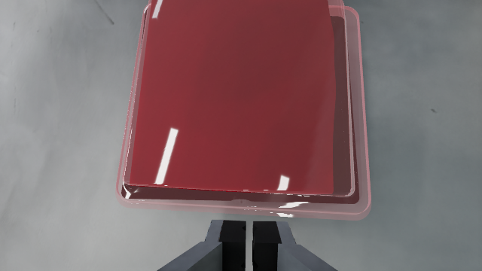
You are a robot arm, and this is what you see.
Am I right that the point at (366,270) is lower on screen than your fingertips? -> Yes
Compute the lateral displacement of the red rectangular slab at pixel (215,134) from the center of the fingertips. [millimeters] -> Left 19 millimetres
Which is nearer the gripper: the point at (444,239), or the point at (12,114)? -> The point at (444,239)
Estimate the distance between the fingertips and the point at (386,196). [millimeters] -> 140 millimetres
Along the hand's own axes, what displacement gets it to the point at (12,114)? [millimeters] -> Left 218 millimetres, up 52 millimetres and forward 95 millimetres
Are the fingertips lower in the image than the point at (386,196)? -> Yes
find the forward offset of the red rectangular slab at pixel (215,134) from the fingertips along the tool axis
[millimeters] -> 30 millimetres
